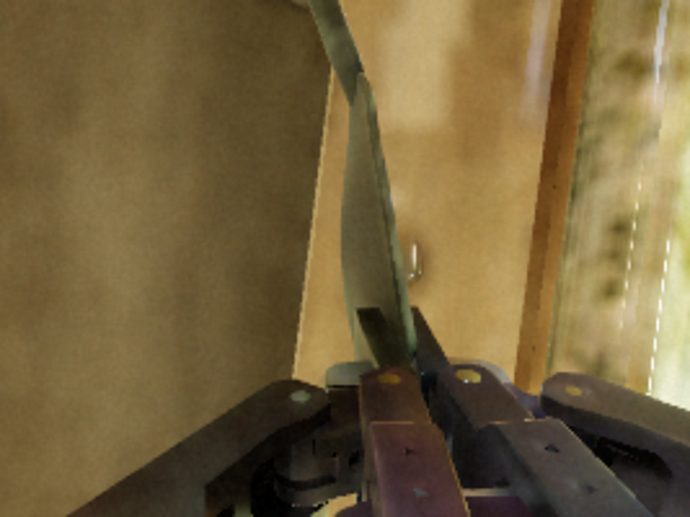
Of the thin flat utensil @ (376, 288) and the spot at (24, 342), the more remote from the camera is the spot at (24, 342).
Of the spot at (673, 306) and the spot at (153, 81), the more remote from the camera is the spot at (153, 81).
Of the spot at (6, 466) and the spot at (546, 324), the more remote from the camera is the spot at (6, 466).
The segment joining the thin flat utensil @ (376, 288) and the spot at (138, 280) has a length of 0.398 m.
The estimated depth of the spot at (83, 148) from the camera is 0.483 m.
